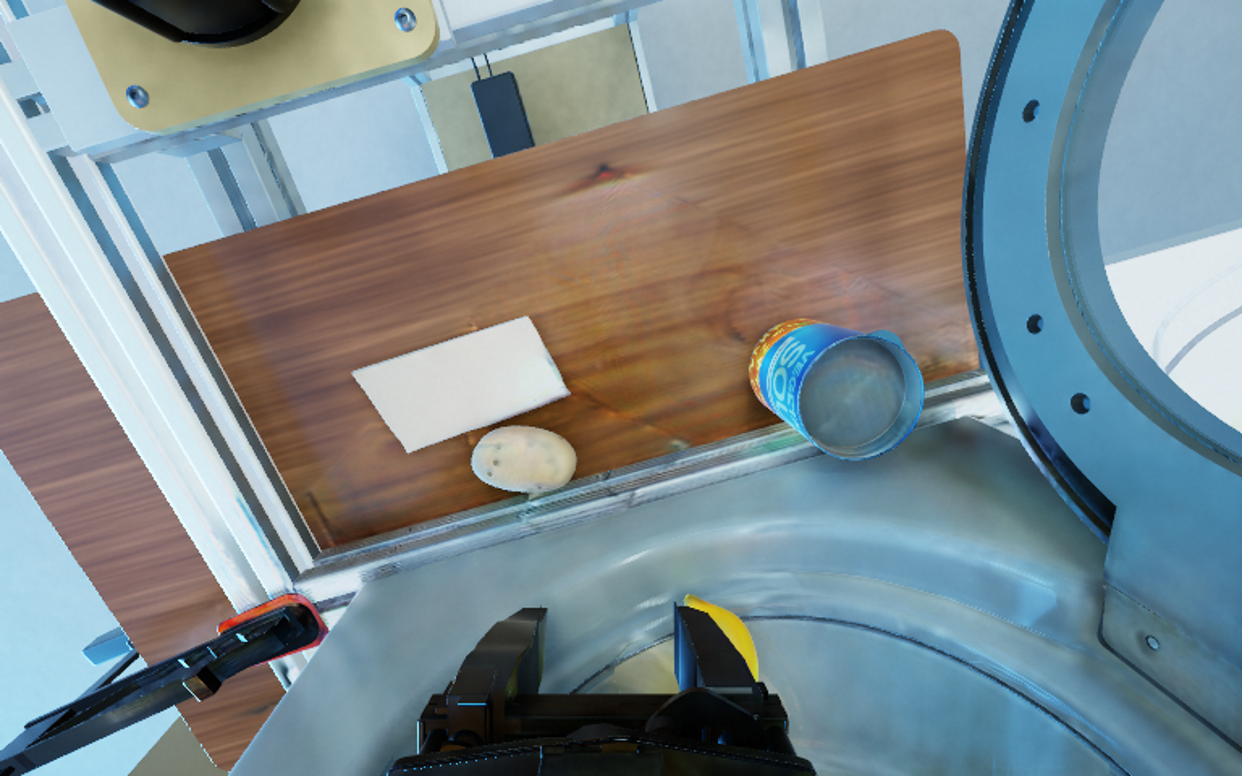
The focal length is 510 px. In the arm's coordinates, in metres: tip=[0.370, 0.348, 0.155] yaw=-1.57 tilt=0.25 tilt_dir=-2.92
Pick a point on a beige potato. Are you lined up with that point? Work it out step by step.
Beige potato: at (531, 451)
Going straight down, the gripper lands at: (601, 455)
Error right in the image ≈ -0.042 m
Error up in the image ≈ 0.016 m
Image right, in the arm's axes = (cos(yaw), sin(yaw)) = (cos(-1.57), sin(-1.57)) = (0.001, -1.000)
Image up, in the arm's axes = (-sin(yaw), cos(yaw)) = (1.000, 0.001)
Move = error right · image right + error up · image up = -0.042 · (0.001, -1.000) + 0.016 · (1.000, 0.001) = (0.016, 0.042) m
New position = tip + move = (0.370, 0.348) + (0.016, 0.042) = (0.386, 0.390) m
Length of the move = √(0.016² + 0.042²) = 0.045 m
Lined up (within 0.02 m)? 0.045 ≥ 0.02, so no
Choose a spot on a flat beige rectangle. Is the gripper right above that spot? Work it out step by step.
Flat beige rectangle: at (516, 374)
Going straight down, the gripper lands at: (601, 455)
Error right in the image ≈ -0.052 m
Error up in the image ≈ 0.057 m
Image right, in the arm's axes = (cos(yaw), sin(yaw)) = (cos(-1.57), sin(-1.57)) = (0.001, -1.000)
Image up, in the arm's axes = (-sin(yaw), cos(yaw)) = (1.000, 0.001)
Move = error right · image right + error up · image up = -0.052 · (0.001, -1.000) + 0.057 · (1.000, 0.001) = (0.057, 0.052) m
New position = tip + move = (0.370, 0.348) + (0.057, 0.052) = (0.427, 0.400) m
Length of the move = √(0.057² + 0.052²) = 0.077 m
Lined up (within 0.02 m)? 0.077 ≥ 0.02, so no
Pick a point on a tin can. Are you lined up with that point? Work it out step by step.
Tin can: at (781, 359)
Going straight down, the gripper lands at: (601, 455)
Error right in the image ≈ 0.097 m
Error up in the image ≈ 0.075 m
Image right, in the arm's axes = (cos(yaw), sin(yaw)) = (cos(-1.57), sin(-1.57)) = (0.001, -1.000)
Image up, in the arm's axes = (-sin(yaw), cos(yaw)) = (1.000, 0.001)
Move = error right · image right + error up · image up = 0.097 · (0.001, -1.000) + 0.075 · (1.000, 0.001) = (0.075, -0.097) m
New position = tip + move = (0.370, 0.348) + (0.075, -0.097) = (0.445, 0.251) m
Length of the move = √(0.075² + (-0.097)²) = 0.123 m
Lined up (within 0.02 m)? 0.123 ≥ 0.02, so no
